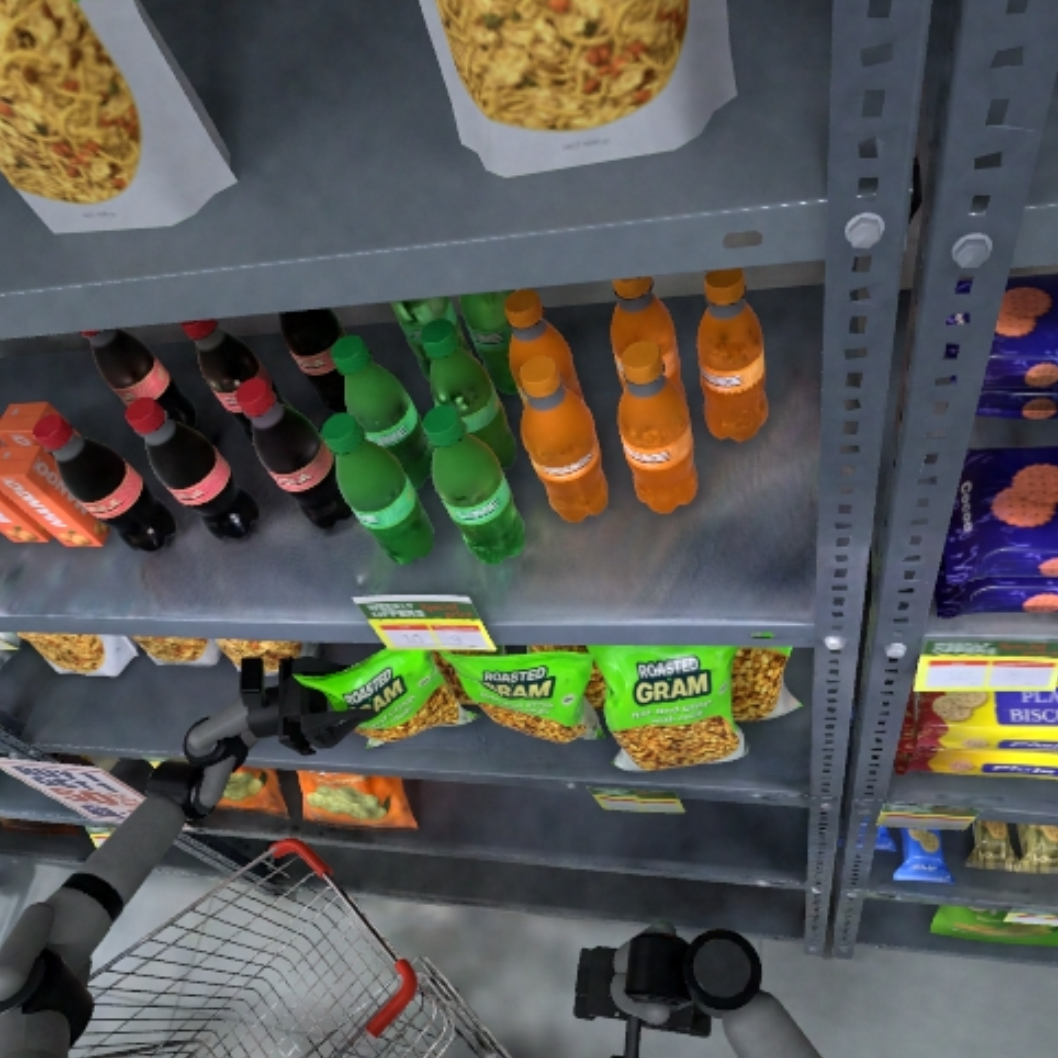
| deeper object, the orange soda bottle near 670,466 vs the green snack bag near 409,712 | The green snack bag. |
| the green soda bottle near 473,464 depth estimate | 0.73 m. |
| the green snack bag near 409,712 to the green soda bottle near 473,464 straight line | 0.42 m. |
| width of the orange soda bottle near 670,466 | 0.05 m. |
